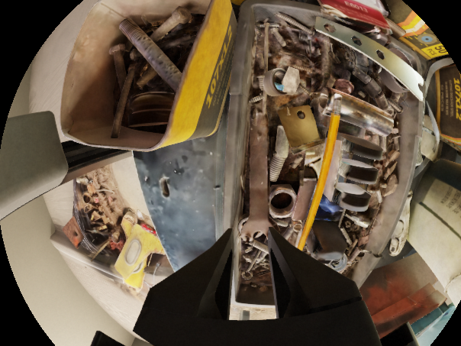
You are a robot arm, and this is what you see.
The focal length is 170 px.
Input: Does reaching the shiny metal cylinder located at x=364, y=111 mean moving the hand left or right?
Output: To reach the shiny metal cylinder located at x=364, y=111, the hand has to go right.
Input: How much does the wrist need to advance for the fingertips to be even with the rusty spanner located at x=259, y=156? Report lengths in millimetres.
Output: Looking down the gripper's axis, the fingertips are behind the rusty spanner located at x=259, y=156 by 69 millimetres.
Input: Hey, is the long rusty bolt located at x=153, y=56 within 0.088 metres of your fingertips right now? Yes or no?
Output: no
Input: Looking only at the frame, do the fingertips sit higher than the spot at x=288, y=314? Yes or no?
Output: Yes.
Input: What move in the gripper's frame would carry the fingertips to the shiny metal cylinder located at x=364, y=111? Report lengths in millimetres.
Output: The hand-frame displacement from the fingertips to the shiny metal cylinder located at x=364, y=111 is 105 millimetres to the right, 92 millimetres up and 45 millimetres forward.
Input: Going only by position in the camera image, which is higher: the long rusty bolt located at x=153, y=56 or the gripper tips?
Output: The long rusty bolt located at x=153, y=56 is higher in the camera image.
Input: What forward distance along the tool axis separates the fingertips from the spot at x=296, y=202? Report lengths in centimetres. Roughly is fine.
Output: Along the tool axis, the spot at x=296, y=202 sits beyond the tool tip by 6 centimetres.
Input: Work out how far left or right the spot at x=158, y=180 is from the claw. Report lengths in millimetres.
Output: To line the gripper up with the spot at x=158, y=180, it needs to move 119 millimetres to the left.
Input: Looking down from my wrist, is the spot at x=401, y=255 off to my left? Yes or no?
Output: no
